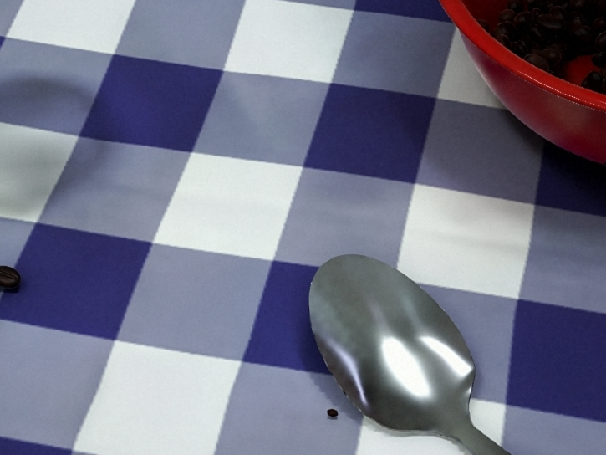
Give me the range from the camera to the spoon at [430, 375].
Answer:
approx. 48.8 centimetres
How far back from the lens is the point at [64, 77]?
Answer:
approx. 58.5 centimetres
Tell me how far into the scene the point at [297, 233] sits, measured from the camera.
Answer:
approx. 53.3 centimetres
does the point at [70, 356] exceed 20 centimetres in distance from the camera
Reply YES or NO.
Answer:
YES
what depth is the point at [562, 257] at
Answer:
approx. 52.6 centimetres
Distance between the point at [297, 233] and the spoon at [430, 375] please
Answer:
approx. 7.3 centimetres
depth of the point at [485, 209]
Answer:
approx. 54.1 centimetres
